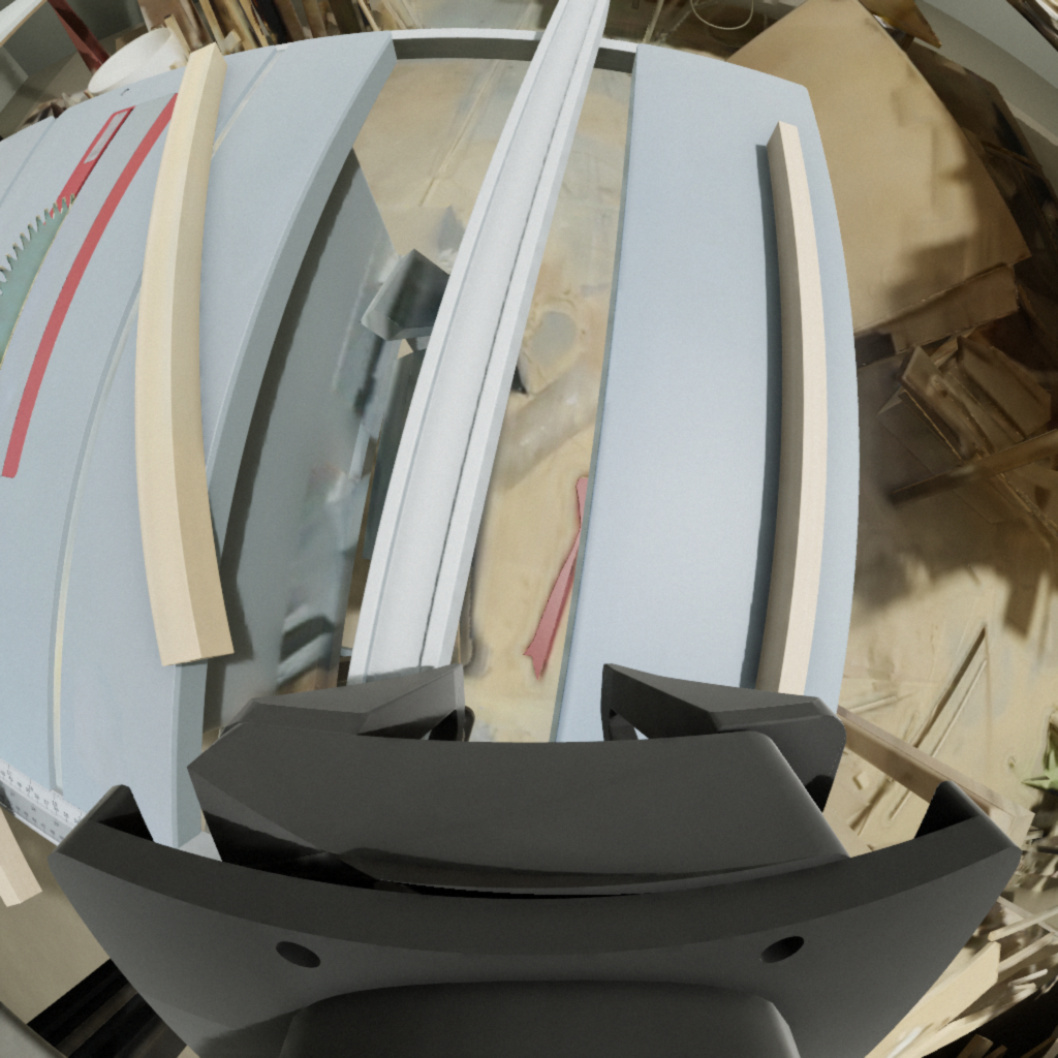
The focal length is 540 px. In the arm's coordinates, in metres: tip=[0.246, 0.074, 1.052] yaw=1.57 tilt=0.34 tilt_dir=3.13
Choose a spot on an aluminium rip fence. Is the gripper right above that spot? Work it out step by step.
Aluminium rip fence: at (469, 387)
Going straight down, the gripper lands at: (528, 608)
Error right in the picture: about -0.021 m
Error up in the picture: about 0.095 m
Picture right, in the arm's axes = (cos(yaw), sin(yaw)) = (cos(1.57), sin(1.57)) = (0.001, 1.000)
Picture up, in the arm's axes = (-sin(yaw), cos(yaw)) = (-1.000, 0.001)
Move = error right * picture right + error up * picture up = -0.021 * (0.001, 1.000) + 0.095 * (-1.000, 0.001) = (-0.095, -0.021) m
New position = tip + move = (0.246, 0.074) + (-0.095, -0.021) = (0.151, 0.053) m
Length of the move = sqrt((-0.095)^2 + (-0.021)^2) = 0.097 m
Lined up (within 0.02 m)? 0.097 >= 0.02, so no
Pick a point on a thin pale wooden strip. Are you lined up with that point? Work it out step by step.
Thin pale wooden strip: at (801, 306)
Going straight down, the gripper lands at: (528, 608)
Error right in the picture: about 0.127 m
Error up in the picture: about 0.154 m
Picture right, in the arm's axes = (cos(yaw), sin(yaw)) = (cos(1.57), sin(1.57)) = (0.001, 1.000)
Picture up, in the arm's axes = (-sin(yaw), cos(yaw)) = (-1.000, 0.001)
Move = error right * picture right + error up * picture up = 0.127 * (0.001, 1.000) + 0.154 * (-1.000, 0.001) = (-0.154, 0.127) m
New position = tip + move = (0.246, 0.074) + (-0.154, 0.127) = (0.092, 0.201) m
Length of the move = sqrt((-0.154)^2 + 0.127^2) = 0.200 m
Lined up (within 0.02 m)? 0.200 >= 0.02, so no
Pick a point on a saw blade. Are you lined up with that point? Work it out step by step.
Saw blade: at (21, 275)
Going straight down, the gripper lands at: (528, 608)
Error right in the picture: about -0.371 m
Error up in the picture: about 0.237 m
Picture right, in the arm's axes = (cos(yaw), sin(yaw)) = (cos(1.57), sin(1.57)) = (0.001, 1.000)
Picture up, in the arm's axes = (-sin(yaw), cos(yaw)) = (-1.000, 0.001)
Move = error right * picture right + error up * picture up = -0.371 * (0.001, 1.000) + 0.237 * (-1.000, 0.001) = (-0.237, -0.371) m
New position = tip + move = (0.246, 0.074) + (-0.237, -0.371) = (0.009, -0.297) m
Length of the move = sqrt((-0.237)^2 + (-0.371)^2) = 0.440 m
Lined up (within 0.02 m)? 0.440 >= 0.02, so no
